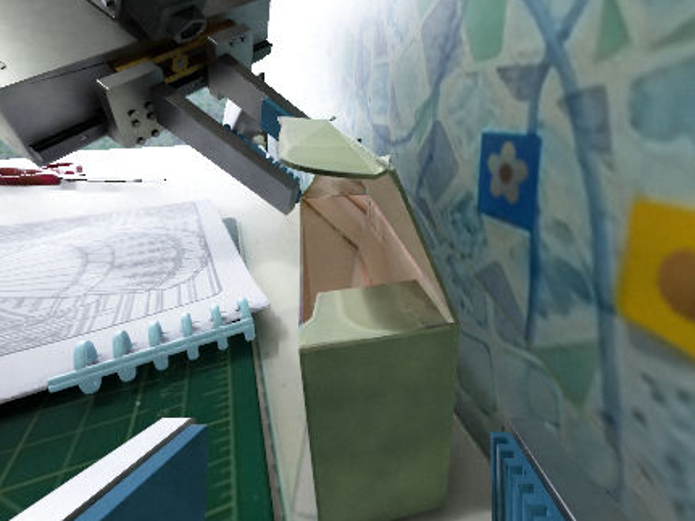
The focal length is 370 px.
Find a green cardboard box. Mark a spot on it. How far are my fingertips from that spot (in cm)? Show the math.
Where the fingertips would meet: at (349, 488), depth ≈ 6.2 cm
Green cardboard box: at (349, 250), depth ≈ 16.1 cm
Ahead = object depth - fingertip depth = 16.1 - 6.2 = 9.9 cm
Right of the fingertips ≈ -1.3 cm
Down from the fingertips ≈ -3.4 cm
Straight-line distance = √(ahead² + right² + down²) = √(9.9² + (-1.3)² + (-3.4)²) = 10.5 cm
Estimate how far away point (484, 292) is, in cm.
10.4
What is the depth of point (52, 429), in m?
0.101
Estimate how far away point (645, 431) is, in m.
0.064
